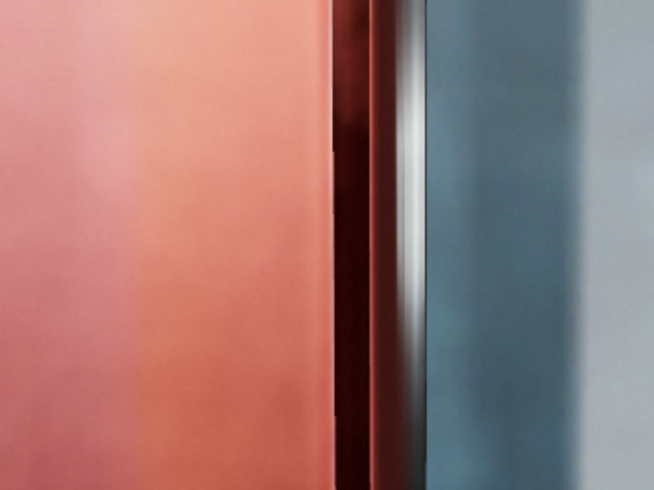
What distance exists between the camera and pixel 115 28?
0.243ft

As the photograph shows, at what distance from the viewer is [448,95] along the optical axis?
0.084m

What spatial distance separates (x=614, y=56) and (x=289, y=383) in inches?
1.02

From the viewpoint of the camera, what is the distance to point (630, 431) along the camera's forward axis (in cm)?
8.7

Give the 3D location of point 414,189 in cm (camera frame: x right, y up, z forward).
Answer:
(0.5, 0.3, 8.5)

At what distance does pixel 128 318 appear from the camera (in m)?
0.076

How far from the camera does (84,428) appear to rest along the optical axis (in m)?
0.076

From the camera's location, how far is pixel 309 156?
76 mm

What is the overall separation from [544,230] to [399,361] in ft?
0.035

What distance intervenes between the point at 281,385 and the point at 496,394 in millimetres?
15

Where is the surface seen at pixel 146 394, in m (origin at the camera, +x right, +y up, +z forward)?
(-0.009, -0.007, 0.076)

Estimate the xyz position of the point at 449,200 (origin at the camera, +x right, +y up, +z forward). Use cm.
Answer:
(0.7, 0.2, 8.5)

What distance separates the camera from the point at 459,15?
0.084 m

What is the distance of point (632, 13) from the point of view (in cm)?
8.5

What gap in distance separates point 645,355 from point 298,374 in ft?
0.071

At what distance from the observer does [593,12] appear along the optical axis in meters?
0.085
